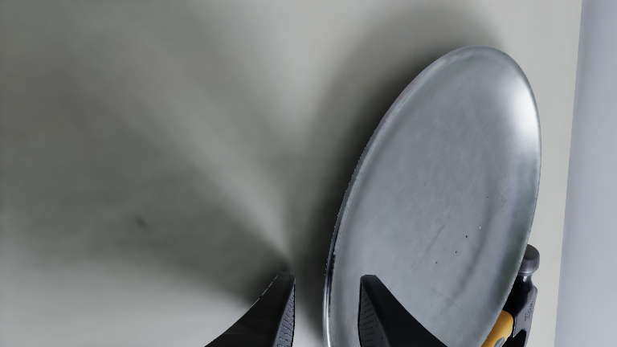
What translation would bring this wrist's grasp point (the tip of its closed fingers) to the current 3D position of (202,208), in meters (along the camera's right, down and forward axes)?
(-0.040, -0.036, -0.023)

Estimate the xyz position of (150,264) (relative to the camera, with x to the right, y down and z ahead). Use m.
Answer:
(-0.046, 0.026, 0.086)

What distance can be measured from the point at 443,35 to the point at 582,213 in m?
0.309

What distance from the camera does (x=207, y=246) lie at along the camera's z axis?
9.5 centimetres

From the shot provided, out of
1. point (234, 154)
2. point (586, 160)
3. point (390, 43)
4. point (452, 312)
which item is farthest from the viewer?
point (586, 160)

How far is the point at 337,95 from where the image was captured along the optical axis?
0.114m

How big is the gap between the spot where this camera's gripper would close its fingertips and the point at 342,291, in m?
0.019

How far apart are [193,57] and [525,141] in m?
0.216

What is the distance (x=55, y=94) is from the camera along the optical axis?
0.067 metres

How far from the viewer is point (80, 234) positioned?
0.075 metres

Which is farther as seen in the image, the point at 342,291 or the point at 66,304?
the point at 342,291

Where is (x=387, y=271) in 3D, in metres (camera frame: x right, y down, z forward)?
(0.041, 0.051, 0.153)

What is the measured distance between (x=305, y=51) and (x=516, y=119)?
0.162 meters

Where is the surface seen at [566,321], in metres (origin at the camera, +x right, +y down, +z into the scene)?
(0.347, 0.199, 0.397)

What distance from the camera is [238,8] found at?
8.7 centimetres

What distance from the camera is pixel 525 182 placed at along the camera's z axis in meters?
0.215

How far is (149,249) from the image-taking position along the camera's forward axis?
0.085 m

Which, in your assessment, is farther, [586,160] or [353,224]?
[586,160]

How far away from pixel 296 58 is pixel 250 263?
0.240 feet

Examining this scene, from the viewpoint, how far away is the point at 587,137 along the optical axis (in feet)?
0.936

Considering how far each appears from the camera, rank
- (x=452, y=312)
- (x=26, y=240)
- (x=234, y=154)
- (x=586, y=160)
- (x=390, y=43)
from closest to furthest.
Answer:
(x=26, y=240) < (x=234, y=154) < (x=390, y=43) < (x=452, y=312) < (x=586, y=160)

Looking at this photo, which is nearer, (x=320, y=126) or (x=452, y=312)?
(x=320, y=126)

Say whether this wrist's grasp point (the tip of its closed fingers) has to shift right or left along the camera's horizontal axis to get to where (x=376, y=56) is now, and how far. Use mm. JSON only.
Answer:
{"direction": "right", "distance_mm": 21}

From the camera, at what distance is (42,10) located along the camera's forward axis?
0.208 ft

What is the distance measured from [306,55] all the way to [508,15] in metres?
0.154

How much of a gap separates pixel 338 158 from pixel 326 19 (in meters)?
0.051

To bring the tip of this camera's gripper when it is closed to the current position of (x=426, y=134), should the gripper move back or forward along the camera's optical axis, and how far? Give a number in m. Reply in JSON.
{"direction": "forward", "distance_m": 0.036}
